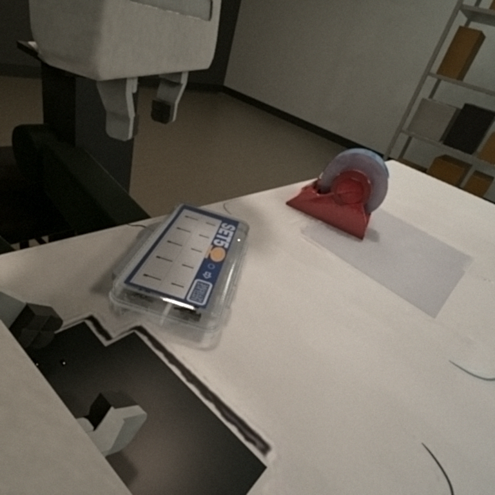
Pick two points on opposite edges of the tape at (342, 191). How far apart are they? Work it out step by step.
Actual size ~ 8.8 cm
Edges: (325, 222), (359, 149)
Size in pixels = sqrt((359 - 325)**2 + (222 - 149)**2) = 81 px
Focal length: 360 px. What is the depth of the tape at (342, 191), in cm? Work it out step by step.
Distance = focal length * actual size / size in pixels = 360 * 8.8 / 81 = 39.1 cm
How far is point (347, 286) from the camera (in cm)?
30.7
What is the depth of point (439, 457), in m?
0.190
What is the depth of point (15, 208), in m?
0.749
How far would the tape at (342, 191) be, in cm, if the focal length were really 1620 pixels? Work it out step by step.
Distance = focal length * actual size / size in pixels = 1620 * 8.8 / 81 = 176.0 cm
